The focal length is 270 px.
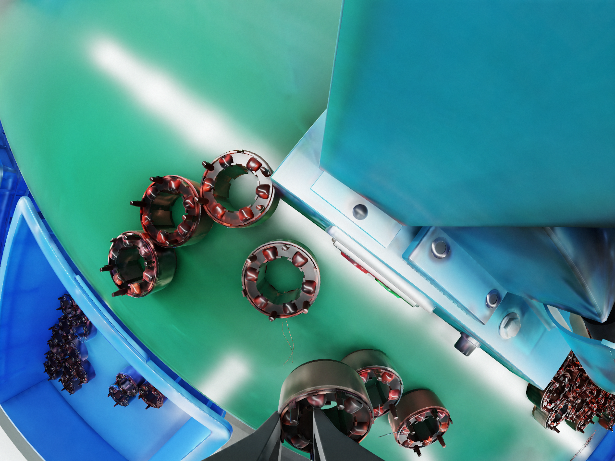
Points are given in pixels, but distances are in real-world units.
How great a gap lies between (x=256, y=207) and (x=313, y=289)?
58mm

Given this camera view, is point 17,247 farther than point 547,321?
Yes

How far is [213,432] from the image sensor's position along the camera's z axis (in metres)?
0.190

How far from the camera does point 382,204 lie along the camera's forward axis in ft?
0.391

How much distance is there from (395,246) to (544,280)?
0.076m

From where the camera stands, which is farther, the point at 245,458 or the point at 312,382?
the point at 312,382

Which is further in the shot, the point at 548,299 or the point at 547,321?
the point at 547,321

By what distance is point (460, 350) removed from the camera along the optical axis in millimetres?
156

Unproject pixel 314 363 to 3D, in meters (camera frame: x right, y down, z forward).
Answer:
(0.004, 0.072, 0.132)

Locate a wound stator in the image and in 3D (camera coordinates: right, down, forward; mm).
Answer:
(256, 290), at (-32, 37, 160)

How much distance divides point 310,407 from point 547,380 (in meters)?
0.207

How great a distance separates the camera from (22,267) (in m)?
0.217

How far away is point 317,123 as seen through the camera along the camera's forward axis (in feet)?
0.434

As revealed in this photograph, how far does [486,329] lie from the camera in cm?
13.3

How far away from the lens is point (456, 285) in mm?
117

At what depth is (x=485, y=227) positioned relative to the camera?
8.0 centimetres

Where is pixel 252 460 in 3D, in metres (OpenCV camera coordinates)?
(-0.017, 0.071, 0.060)

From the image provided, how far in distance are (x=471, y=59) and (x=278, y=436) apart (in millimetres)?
146
